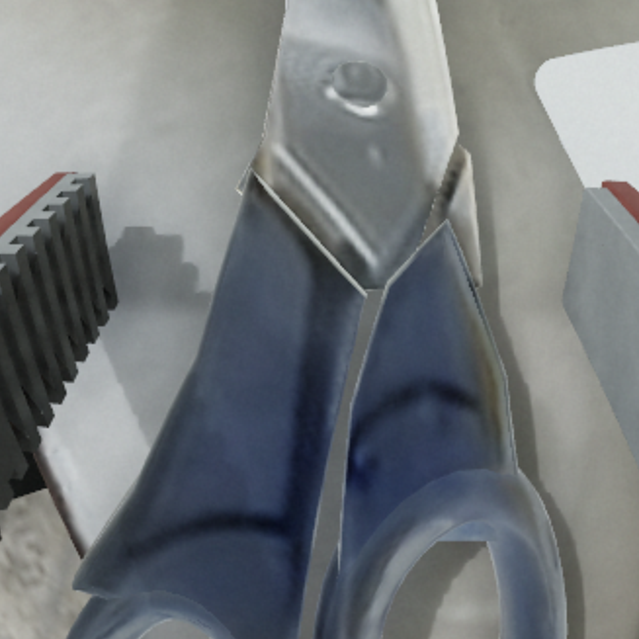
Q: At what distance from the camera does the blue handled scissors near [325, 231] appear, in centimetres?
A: 7.7 centimetres
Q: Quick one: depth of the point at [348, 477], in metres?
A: 0.074 metres
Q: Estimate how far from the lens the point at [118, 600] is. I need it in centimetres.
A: 7.4 centimetres
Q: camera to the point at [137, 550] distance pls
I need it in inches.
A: 2.9 inches
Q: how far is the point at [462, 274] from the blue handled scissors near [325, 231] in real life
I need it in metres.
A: 0.018 metres
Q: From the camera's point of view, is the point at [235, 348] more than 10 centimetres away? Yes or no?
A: No
